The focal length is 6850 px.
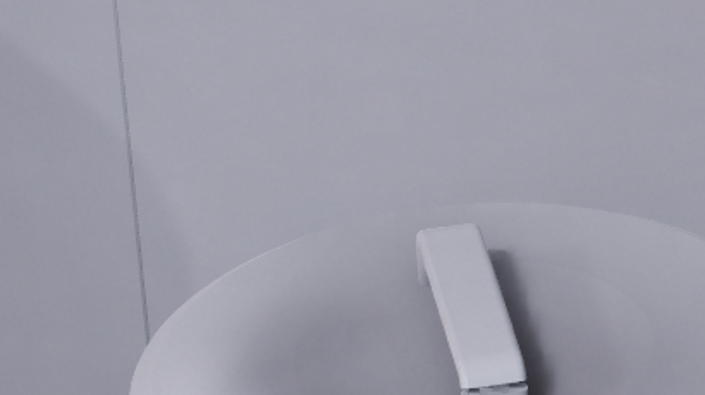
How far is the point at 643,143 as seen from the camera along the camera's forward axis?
2051 mm

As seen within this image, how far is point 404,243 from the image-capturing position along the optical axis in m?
1.955

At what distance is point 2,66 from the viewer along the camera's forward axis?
211.3cm

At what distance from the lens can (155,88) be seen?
6.885ft

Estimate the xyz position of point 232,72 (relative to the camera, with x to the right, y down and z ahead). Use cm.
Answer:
(-3.6, -3.8, 208.6)

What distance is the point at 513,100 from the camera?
2.059 m

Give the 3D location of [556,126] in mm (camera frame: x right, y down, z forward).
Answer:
(61, -21, 2058)

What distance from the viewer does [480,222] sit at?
1964 millimetres

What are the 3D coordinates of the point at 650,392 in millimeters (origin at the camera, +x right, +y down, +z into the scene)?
(82, 53, 1871)

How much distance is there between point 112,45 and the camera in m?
2.096

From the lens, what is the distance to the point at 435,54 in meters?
2.059

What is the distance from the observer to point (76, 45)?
210.0 centimetres
